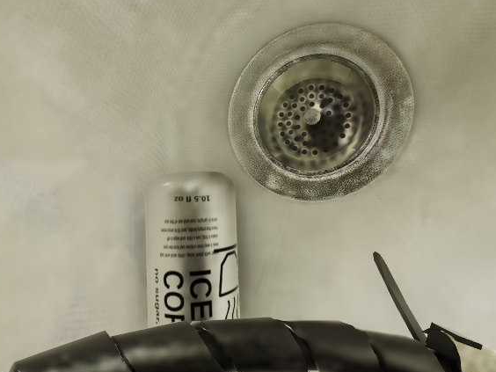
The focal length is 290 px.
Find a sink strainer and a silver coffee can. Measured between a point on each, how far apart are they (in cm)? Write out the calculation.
Sink strainer: at (311, 126), depth: about 20.9 cm
Silver coffee can: at (186, 290), depth: about 15.5 cm
Offset across the image: about 13.0 cm
Depth offset = 20.9 - 15.5 = 5.4 cm
Total distance = sqrt(offset across the image^2 + depth offset^2) = sqrt(13.0^2 + 5.4^2) = 14.1 cm
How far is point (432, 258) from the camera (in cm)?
16.6
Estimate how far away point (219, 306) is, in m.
0.16
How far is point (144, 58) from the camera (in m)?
0.18
